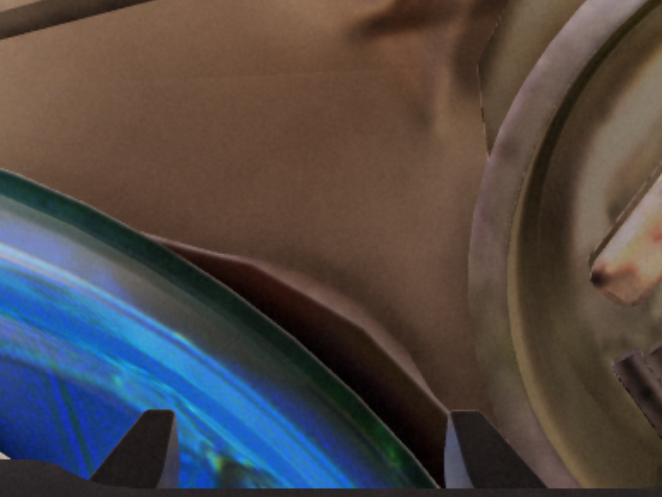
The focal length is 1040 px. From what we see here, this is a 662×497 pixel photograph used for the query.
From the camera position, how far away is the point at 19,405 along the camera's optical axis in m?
0.242

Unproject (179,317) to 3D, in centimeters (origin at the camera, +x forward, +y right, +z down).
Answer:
(19.5, -2.9, 1.3)

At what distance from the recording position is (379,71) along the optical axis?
29.0cm

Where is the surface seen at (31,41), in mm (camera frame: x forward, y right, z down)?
(310, -90, -62)

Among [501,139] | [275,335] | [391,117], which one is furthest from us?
[391,117]

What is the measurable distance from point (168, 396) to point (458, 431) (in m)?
0.107

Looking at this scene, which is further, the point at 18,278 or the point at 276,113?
the point at 276,113

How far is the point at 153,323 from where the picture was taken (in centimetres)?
19.9

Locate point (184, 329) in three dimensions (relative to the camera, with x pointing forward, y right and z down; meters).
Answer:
(0.196, -0.028, 0.015)

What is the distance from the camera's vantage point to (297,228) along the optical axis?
30.9 centimetres

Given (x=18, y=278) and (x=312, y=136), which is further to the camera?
(x=312, y=136)

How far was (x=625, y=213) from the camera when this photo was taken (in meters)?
0.282

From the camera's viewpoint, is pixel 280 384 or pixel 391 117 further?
pixel 391 117

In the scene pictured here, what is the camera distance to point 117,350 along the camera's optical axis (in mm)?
218

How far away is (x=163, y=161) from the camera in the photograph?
312 mm

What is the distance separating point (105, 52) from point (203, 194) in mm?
51

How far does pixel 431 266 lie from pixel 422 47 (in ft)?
0.207

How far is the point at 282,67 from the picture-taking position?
0.970 ft

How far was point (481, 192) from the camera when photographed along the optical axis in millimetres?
251

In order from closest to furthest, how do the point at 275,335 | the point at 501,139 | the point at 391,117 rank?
the point at 275,335 → the point at 501,139 → the point at 391,117

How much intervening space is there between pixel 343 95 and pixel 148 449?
0.595ft

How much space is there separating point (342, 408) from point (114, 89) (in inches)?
6.13

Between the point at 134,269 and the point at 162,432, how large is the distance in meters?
0.066
